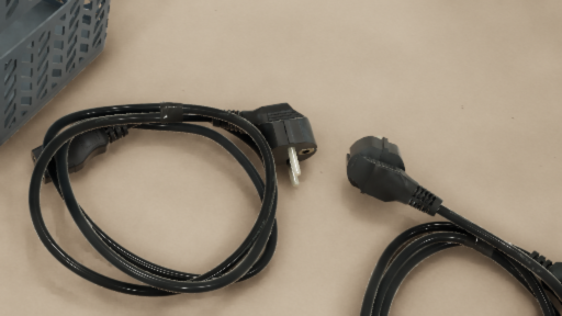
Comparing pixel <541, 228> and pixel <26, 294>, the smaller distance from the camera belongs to pixel <26, 294>.
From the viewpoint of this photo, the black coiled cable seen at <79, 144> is 654mm away.
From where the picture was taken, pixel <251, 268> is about 612mm away.
